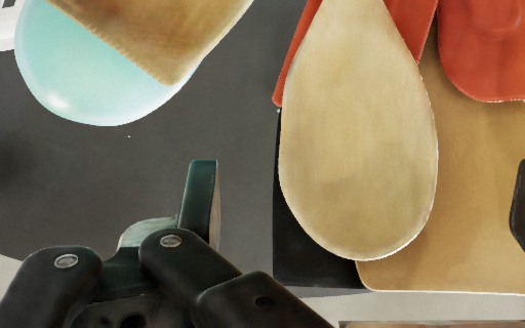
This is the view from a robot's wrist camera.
Is the gripper more to the left than the wooden spoon is? -> Yes.
Is the gripper more to the left than pixel (423, 274) is? -> Yes.
How much reach is still needed along the approach axis to get level with the wooden spoon? No need to be exact. -> 6 cm.
On the wrist camera, does the arm need to shift up or down to be pointed dead at pixel (335, 284)? -> Down.
What's the remaining forward stroke to pixel (360, 172)? No need to be exact. -> 5 cm.
How far must you still advance to be level with pixel (423, 274)? No need to be exact. -> 4 cm.
you need to point at pixel (423, 274) - up or down in your camera picture? -> Down.
Are the gripper and pixel (360, 172) aligned to within 5 cm? -> Yes.
